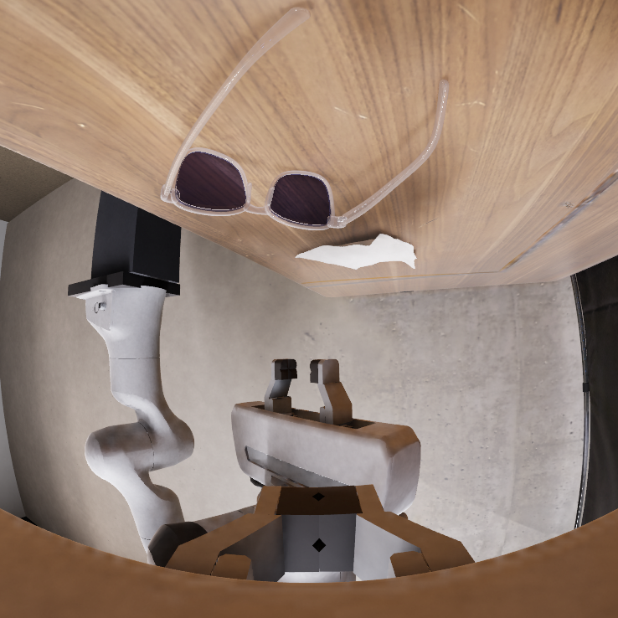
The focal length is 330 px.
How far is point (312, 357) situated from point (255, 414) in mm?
742

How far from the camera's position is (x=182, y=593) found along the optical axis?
0.026 meters

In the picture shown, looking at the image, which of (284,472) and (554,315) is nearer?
(284,472)

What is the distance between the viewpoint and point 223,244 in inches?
17.01

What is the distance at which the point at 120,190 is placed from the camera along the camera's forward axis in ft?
0.808

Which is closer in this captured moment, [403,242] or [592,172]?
[592,172]

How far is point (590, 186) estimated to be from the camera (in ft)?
0.768

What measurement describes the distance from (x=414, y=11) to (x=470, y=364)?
943 millimetres

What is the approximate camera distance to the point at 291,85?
15.2 centimetres

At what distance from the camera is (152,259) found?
1.970 feet

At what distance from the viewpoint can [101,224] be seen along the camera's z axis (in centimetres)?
59.3

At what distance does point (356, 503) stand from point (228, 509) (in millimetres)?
1283

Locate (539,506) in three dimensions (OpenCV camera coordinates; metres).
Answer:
(0.761, 0.647, 0.764)

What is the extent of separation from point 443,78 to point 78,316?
69.42 inches

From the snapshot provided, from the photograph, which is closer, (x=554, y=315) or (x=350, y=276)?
(x=350, y=276)

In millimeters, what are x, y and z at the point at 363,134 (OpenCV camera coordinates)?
(37, -119, 201)

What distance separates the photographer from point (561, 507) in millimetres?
737
